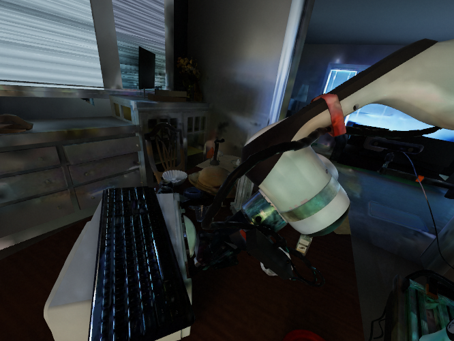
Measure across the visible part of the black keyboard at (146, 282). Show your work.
Physical span ≈ 15.6 cm
Edges: (94, 277), (185, 286)
Apparent span = √((185 − 94)² + (286 − 277)²) = 91 px
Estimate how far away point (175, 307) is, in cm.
30.3
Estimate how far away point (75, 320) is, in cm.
30.6
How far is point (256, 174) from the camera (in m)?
0.261
